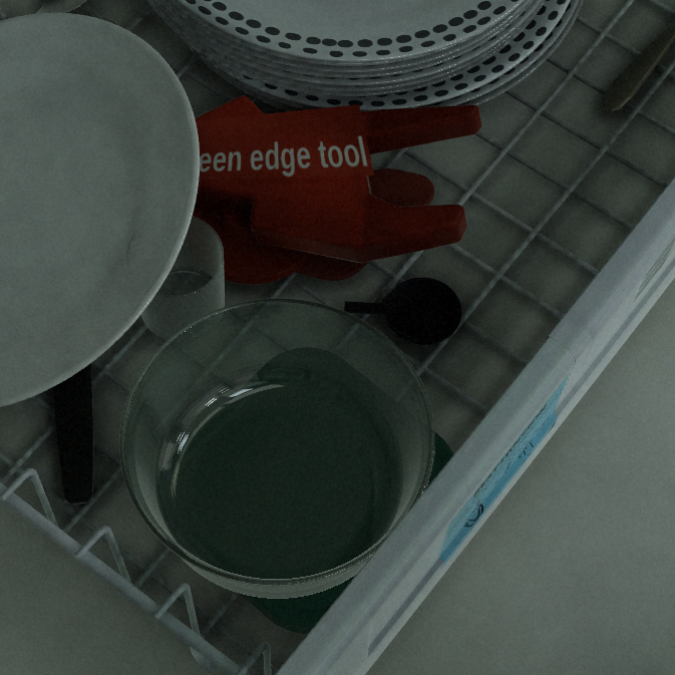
- Report the depth value at the clear bowl @ (218,446). I need it in inches. Leave out the unit.
= 33.6
- Give the depth of point (338,66) relative to the camera. I need it in inches. Leave out the unit.
= 35.8
- From the camera, how far is point (595,421)? I need it in inches. Leave out the unit.
= 34.9
- Let me know the depth of point (453,110). I need it in inches. Leave out the unit.
= 35.3
- Point (207,586) is how far from the camera? I need it in inches. Leave out the unit.
= 33.1
- What's the depth to point (368,18)? I need it in inches. Leave out the unit.
= 36.5
- how far away is point (130,92) from the camera in this shot
I need it in inches. Leave out the unit.
= 35.3
- Give me the range from the camera to point (103,326). I need it in inches. Leave out the unit.
= 33.1
